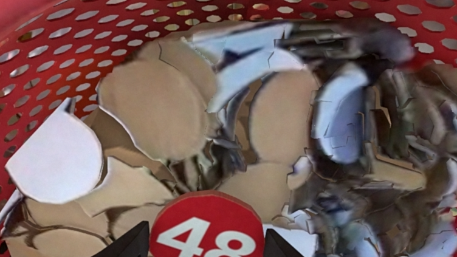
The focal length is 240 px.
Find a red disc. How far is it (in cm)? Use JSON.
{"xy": [191, 253], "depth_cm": 11.7}
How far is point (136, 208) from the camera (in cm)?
16.2
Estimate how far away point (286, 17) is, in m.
0.15
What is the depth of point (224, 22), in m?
0.12
